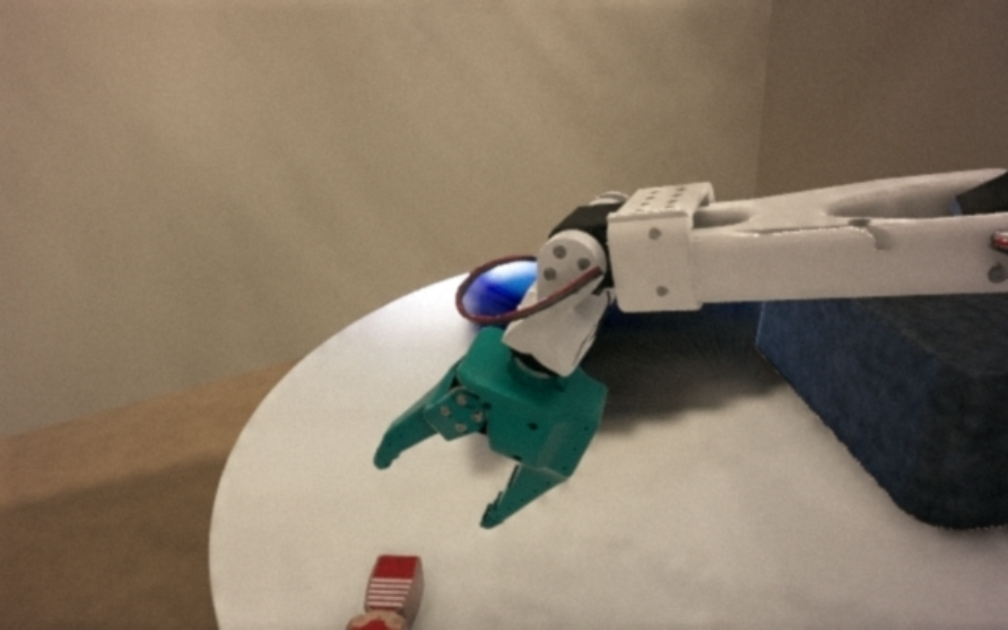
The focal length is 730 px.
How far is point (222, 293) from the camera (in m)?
2.080
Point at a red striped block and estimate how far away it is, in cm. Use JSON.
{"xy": [391, 594], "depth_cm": 36.1}
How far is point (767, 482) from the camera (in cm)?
45.3
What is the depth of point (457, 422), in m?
0.313
